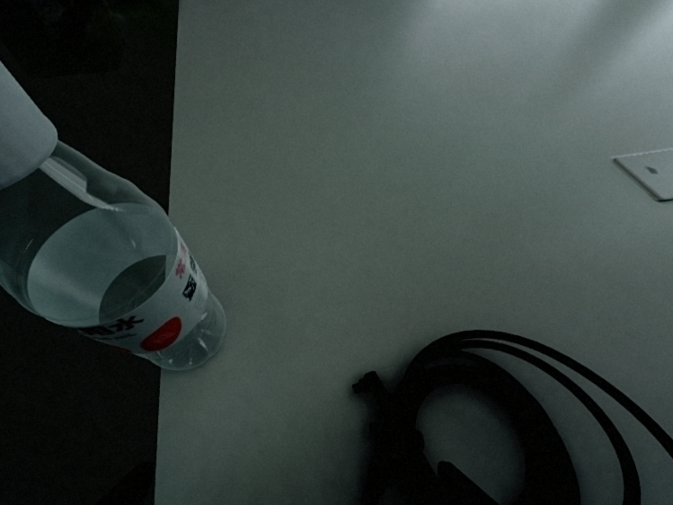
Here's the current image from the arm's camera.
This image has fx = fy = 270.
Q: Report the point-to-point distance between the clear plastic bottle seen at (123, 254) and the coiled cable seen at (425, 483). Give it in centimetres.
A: 17.8
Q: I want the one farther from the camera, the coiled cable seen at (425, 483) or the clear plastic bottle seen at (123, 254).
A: coiled cable
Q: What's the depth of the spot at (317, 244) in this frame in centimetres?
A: 24.1
